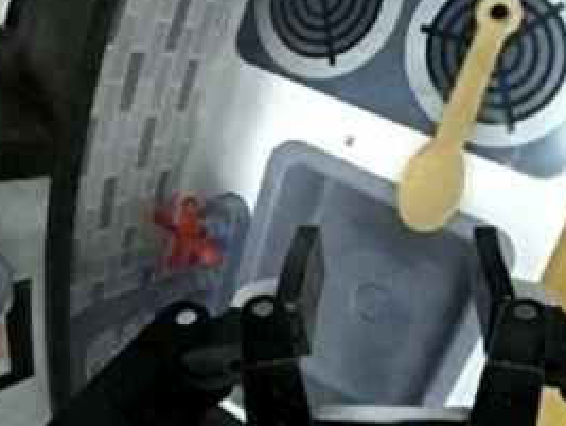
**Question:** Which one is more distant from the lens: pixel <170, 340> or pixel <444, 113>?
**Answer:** pixel <444, 113>

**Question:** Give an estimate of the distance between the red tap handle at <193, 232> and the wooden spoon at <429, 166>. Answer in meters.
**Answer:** 0.168

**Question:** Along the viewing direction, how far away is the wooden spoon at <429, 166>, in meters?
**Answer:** 0.271

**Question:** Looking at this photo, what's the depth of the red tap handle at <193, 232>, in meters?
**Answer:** 0.331

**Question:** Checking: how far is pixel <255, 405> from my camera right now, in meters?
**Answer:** 0.082

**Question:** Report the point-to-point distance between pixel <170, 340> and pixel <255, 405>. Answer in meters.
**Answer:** 0.031

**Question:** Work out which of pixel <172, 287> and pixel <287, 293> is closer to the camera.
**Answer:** pixel <287, 293>

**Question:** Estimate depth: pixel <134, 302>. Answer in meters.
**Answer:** 0.302

